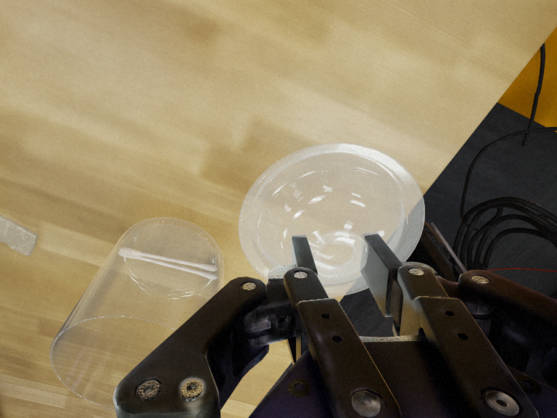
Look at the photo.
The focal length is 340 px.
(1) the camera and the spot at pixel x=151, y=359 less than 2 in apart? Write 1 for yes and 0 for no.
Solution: 0
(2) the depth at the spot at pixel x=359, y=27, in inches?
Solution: 7.4 in
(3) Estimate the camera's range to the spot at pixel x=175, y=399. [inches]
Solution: 2.8 in
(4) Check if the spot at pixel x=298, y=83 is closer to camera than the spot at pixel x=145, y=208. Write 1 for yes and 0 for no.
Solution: 1
